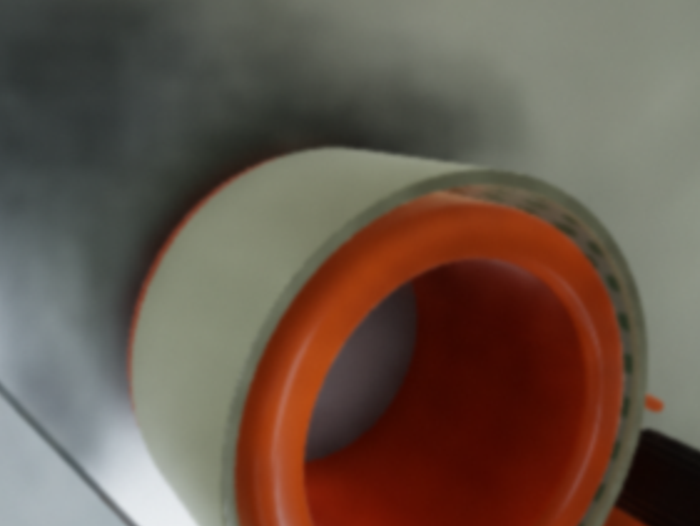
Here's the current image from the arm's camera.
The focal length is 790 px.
**What is the distance between the camera and the spot at (549, 292), in centimetres? Digits only.**
13.6

**What is the distance between the camera and the spot at (643, 350), in centimetres? Digits only.**
14.8

**What is the distance between the camera and the spot at (464, 38), in centimetres? Digits only.**
17.4

**What is the distance between the camera and the spot at (559, 512), in centimetres? Digits only.**
14.5

**What is the distance between the camera and the spot at (539, 108), in centimetres? Digits only.**
19.0

**What is the distance between the camera and the spot at (611, 253), in centimetres? Digits only.**
13.9

